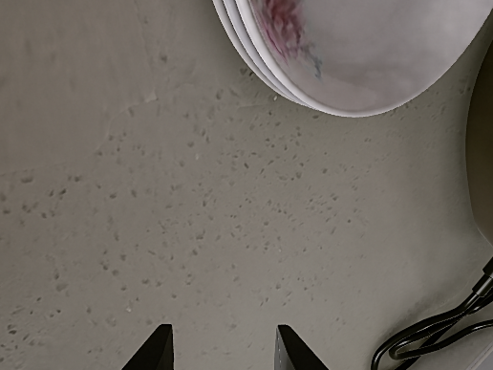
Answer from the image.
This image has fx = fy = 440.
Getting the TCP in line with pixel (201, 92) takes 0.9 centimetres to the left and 4.5 centimetres up.
The black power cord located at (483, 294) lies ahead of the gripper tips, along the gripper axis, by 21.3 centimetres.
Centering the tool tip on pixel (37, 81) calls for a sideways translation of 6.3 centimetres to the left.
The displacement from the fingertips to pixel (179, 38) in the end-effector frame is 1.7 centimetres to the left, 6.6 centimetres up and 8.8 centimetres forward.
In camera coordinates, pixel (37, 81) has a depth of 14.5 centimetres.
The fingertips would draw level with pixel (201, 92) after a forward move of 9.4 centimetres.
